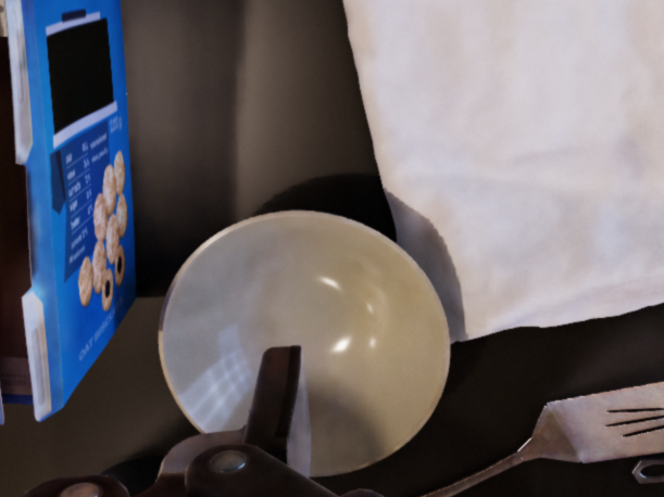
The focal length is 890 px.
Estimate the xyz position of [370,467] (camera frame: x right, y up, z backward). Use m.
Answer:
(0.026, -0.148, -0.590)

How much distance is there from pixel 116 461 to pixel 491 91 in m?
0.349

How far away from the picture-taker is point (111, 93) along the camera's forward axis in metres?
0.490

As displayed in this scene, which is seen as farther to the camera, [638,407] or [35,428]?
[35,428]

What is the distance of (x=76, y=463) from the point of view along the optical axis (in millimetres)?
608

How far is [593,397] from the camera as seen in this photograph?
0.541m

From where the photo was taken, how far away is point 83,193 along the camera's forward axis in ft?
1.461

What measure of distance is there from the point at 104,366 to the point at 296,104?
0.214 metres

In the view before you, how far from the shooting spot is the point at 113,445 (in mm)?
601

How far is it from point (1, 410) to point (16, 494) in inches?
9.51

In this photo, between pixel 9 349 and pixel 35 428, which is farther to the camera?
pixel 35 428

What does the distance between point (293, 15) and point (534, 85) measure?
13.8cm

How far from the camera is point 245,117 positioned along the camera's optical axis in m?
0.522

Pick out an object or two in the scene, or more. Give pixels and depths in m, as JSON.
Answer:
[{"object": "blue box", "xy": [71, 212], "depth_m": 0.427}]

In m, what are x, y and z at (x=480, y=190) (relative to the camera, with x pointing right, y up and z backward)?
(0.085, 0.033, -0.507)

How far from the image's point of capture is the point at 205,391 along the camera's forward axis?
53.2cm

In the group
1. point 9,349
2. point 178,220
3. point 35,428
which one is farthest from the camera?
point 35,428

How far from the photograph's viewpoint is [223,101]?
521 mm
